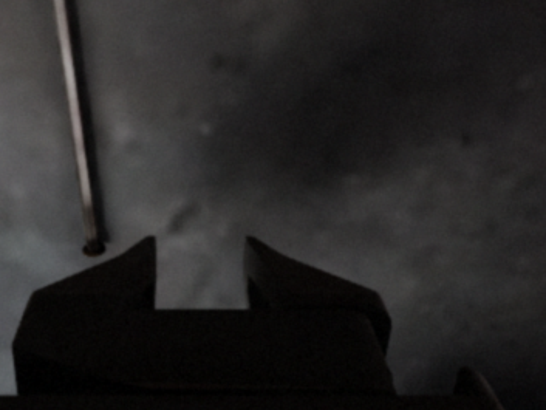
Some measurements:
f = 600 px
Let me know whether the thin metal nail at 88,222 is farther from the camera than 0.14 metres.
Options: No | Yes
Yes
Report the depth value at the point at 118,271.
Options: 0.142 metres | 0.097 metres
0.142 metres
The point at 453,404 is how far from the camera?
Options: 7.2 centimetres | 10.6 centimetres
10.6 centimetres
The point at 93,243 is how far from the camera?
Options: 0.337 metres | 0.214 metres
0.214 metres
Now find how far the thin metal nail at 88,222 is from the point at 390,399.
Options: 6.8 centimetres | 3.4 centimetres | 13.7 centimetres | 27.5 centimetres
13.7 centimetres
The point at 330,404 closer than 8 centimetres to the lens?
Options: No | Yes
No
